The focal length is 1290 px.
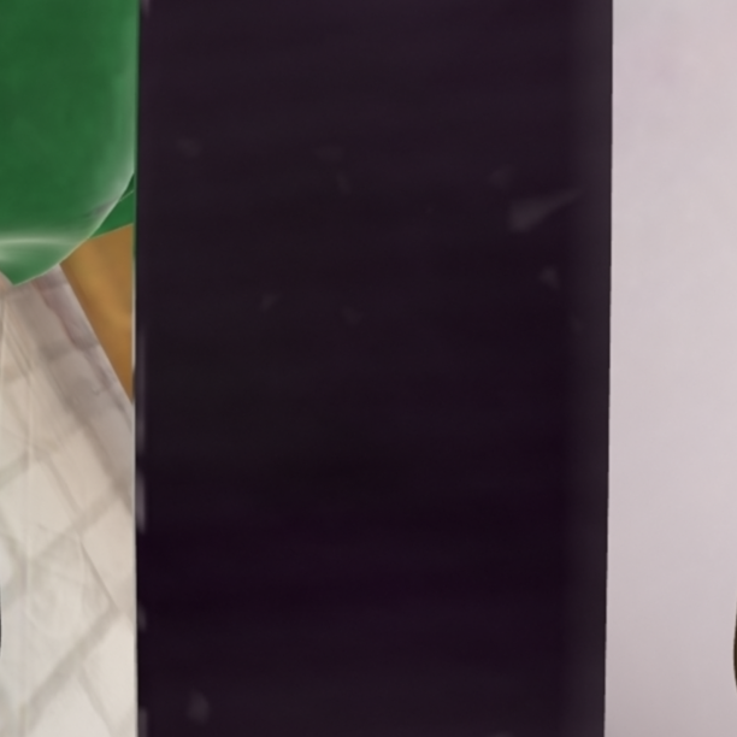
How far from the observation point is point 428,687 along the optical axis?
5.40 inches

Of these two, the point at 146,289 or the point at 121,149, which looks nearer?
the point at 146,289

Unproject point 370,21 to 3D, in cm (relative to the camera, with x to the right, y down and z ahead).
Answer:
(0.0, -3.6, 13.4)

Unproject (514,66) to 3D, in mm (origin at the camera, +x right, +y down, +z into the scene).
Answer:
(15, -31, 132)

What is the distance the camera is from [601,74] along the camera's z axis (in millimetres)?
130

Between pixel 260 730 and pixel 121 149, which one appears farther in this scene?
pixel 121 149

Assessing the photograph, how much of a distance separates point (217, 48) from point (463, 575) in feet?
0.201

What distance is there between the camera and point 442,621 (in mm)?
136

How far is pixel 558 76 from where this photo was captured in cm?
13.1

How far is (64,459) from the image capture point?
90.4 cm

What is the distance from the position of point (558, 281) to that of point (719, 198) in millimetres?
1878

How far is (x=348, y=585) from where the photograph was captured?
0.137 metres

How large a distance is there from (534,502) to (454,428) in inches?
0.44

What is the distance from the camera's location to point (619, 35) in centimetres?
190.9

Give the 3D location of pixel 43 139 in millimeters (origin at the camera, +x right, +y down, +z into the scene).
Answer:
(-99, -70, 392)

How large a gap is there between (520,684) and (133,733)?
2.344ft

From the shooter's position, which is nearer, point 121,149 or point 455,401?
point 455,401

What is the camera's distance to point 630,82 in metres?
1.923

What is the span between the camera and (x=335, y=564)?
0.137 m

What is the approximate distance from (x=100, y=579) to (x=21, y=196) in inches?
20.18
